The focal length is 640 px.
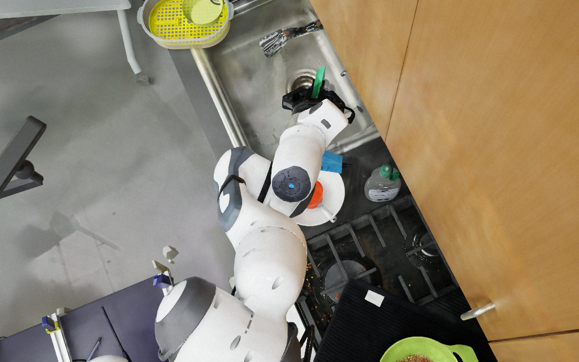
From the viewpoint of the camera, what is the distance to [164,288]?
1.444 metres

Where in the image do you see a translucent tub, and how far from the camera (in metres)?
(216, 35), 1.779 metres

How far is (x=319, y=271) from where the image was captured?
1.528 m

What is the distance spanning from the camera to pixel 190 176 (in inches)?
103.71

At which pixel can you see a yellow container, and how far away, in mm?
(153, 26), 1835 mm

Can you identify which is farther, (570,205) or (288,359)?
(288,359)

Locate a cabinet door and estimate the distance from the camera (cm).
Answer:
[376,41], 94.5 cm

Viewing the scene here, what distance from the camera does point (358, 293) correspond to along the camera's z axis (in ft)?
4.935

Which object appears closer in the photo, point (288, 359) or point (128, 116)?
point (288, 359)

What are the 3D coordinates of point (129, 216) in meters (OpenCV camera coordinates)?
(-0.656, 0.147, 2.604)

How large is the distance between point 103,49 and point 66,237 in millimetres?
848

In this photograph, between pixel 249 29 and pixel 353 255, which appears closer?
pixel 353 255

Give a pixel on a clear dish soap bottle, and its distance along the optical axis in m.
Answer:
(380, 182), 1.493 m

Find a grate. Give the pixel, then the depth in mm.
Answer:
(408, 202), 1572 mm

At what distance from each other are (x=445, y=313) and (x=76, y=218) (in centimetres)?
169.3

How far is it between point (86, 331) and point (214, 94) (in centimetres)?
71.4

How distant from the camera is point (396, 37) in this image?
2.772ft

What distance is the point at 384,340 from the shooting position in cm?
147.1

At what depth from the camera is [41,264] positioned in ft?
8.442

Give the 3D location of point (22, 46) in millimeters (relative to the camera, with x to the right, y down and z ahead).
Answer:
(-1197, -603, 2854)

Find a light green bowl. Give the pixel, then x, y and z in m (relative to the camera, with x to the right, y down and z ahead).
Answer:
(439,350), at (0.335, 0.378, 1.419)

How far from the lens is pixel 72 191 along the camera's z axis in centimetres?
265.0

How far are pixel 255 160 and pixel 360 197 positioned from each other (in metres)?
0.561
